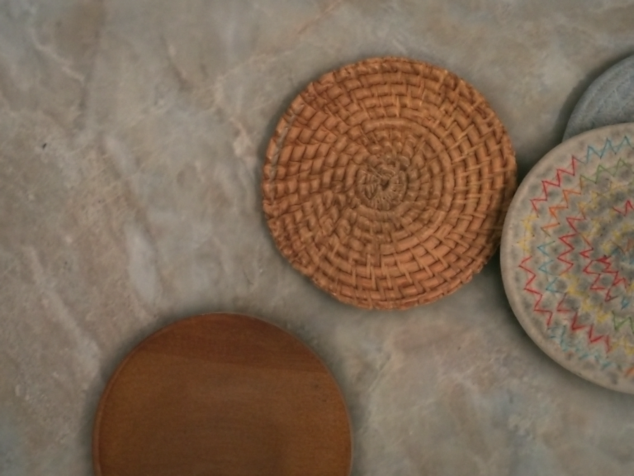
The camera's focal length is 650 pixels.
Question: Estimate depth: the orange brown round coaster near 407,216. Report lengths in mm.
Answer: Depth: 277 millimetres.

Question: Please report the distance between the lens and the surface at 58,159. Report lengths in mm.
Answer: It's 303 millimetres away.

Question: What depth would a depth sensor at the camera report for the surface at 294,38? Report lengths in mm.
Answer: It's about 297 millimetres away.

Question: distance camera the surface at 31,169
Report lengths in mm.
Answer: Estimated at 304 millimetres.

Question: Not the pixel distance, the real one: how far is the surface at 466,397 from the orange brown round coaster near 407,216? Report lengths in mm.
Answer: That's roughly 79 millimetres.

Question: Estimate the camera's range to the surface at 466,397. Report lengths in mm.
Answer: The surface at 466,397 sits about 273 millimetres away.

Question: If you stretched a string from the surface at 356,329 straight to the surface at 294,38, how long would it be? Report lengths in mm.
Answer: It comes to 133 millimetres.

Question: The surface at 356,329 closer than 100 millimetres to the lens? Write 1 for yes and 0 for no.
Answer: 0

